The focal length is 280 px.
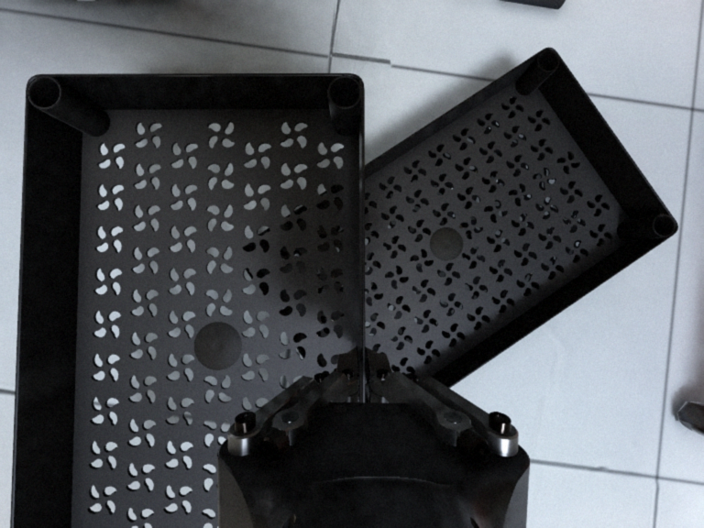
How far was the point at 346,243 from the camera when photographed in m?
0.207

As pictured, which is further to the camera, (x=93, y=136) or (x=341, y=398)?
(x=93, y=136)

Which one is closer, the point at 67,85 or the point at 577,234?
the point at 67,85

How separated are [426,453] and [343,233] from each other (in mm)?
151

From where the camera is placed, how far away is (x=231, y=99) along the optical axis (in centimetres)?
19.8

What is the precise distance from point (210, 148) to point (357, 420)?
0.695 ft

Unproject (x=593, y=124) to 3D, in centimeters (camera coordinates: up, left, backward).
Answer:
(13.8, -23.9, -27.2)

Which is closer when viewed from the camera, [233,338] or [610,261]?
[233,338]

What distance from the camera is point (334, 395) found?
11.0 cm

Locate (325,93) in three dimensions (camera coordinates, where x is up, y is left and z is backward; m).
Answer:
(0.119, 0.018, -0.191)

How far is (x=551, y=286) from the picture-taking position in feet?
0.956

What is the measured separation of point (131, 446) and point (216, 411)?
6.7 centimetres

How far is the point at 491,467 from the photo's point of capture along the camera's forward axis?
0.251 ft

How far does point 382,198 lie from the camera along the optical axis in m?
0.293

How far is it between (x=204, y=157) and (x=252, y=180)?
0.133ft

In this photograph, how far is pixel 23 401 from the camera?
17.2 cm

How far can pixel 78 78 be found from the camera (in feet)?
0.581
